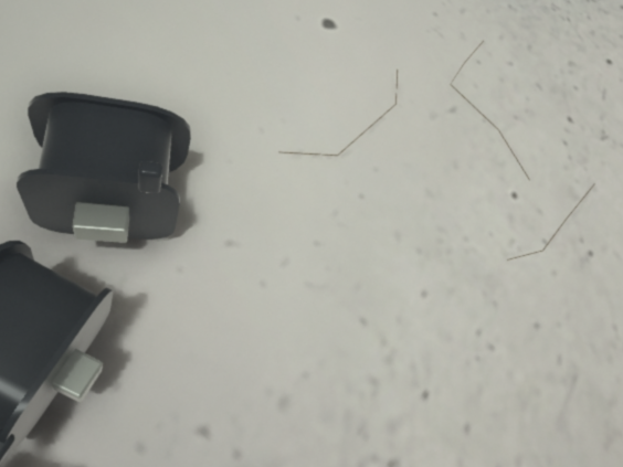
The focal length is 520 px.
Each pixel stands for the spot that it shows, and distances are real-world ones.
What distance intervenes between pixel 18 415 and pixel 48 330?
13 millimetres

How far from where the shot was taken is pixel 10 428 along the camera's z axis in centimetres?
7.9

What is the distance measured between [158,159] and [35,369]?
0.044 meters

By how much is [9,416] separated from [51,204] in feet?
0.136

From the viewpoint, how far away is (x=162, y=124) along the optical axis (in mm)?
109

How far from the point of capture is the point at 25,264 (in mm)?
91

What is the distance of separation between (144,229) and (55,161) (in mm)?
26

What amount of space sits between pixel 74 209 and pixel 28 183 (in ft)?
0.039

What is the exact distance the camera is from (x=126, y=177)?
0.323 feet

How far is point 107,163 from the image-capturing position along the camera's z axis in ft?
0.326

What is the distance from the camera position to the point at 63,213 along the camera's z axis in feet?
0.360

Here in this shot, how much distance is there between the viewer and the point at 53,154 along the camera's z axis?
0.099m

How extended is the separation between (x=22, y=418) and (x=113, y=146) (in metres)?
0.049

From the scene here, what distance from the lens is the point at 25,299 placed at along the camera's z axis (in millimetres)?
87

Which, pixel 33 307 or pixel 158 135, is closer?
pixel 33 307

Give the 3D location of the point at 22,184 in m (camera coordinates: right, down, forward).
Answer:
(-0.053, -0.009, 0.098)

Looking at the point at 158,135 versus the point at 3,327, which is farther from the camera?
the point at 158,135

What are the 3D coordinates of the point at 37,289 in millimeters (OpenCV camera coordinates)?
(-45, 9, 88)

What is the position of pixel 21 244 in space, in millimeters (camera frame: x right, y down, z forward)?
(-49, 2, 92)

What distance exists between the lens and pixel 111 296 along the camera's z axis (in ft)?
0.319

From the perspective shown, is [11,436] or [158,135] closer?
[11,436]
